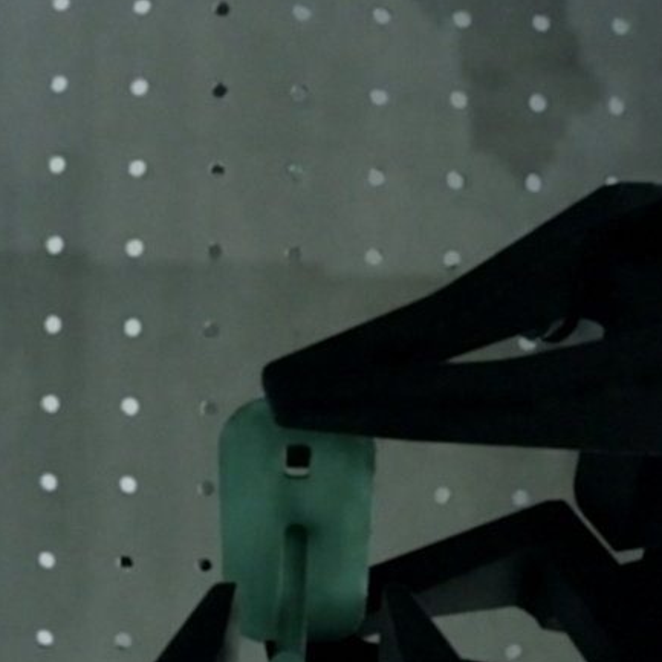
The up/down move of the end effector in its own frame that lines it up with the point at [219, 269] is 12 mm down.
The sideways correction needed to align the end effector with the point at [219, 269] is 30 mm to the left.
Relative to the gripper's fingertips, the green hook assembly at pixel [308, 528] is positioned 0 mm to the left, 2 mm up and 16 mm forward.
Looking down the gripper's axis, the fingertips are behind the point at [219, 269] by 166 mm.
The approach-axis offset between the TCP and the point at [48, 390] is 148 mm.
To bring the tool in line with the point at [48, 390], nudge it left.
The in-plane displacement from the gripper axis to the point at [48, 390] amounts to 86 mm to the left and 47 mm down.
